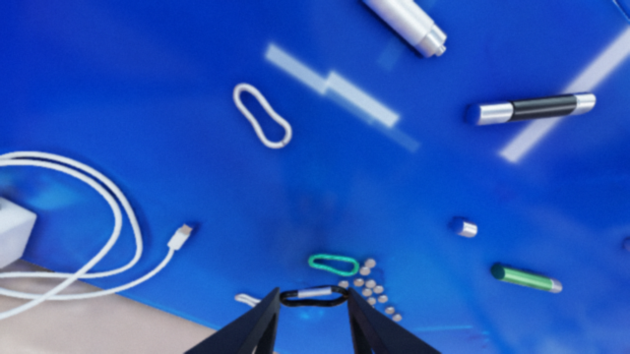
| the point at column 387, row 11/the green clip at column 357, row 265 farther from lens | The green clip at column 357, row 265 |
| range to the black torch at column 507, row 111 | 4.4 inches |
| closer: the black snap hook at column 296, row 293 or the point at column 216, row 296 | The black snap hook at column 296, row 293 |
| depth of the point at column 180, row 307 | 8.1 inches |
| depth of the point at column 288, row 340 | 8.9 inches |
